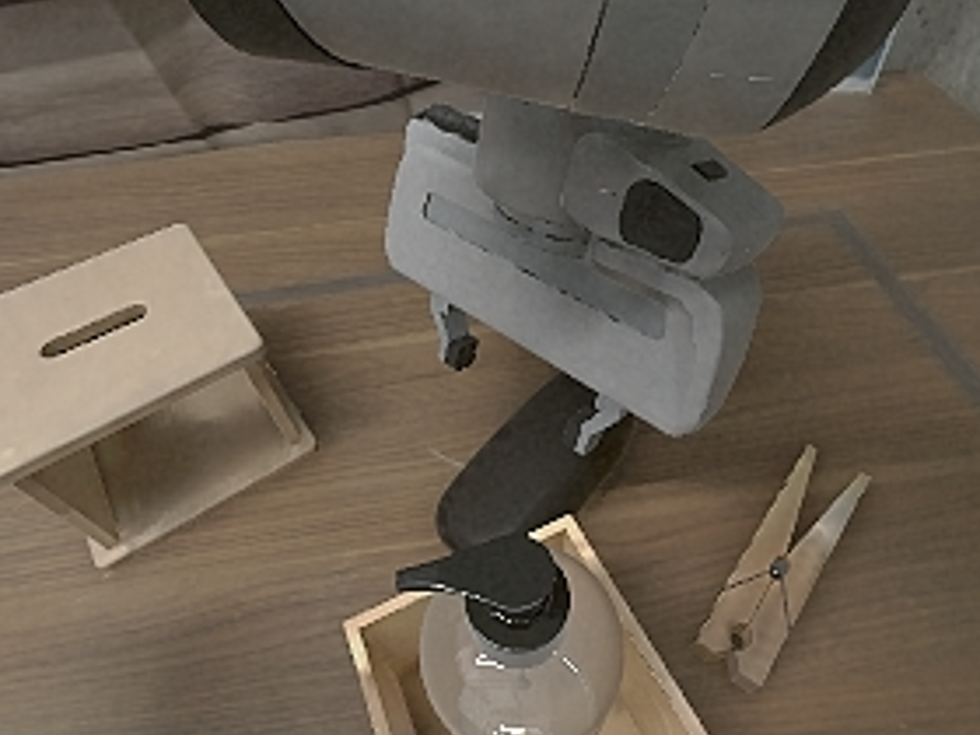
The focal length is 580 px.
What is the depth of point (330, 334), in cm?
48.3
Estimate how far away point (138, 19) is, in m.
0.536
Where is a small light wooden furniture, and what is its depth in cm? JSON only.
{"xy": [75, 355], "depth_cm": 32.7}
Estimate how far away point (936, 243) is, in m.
0.510
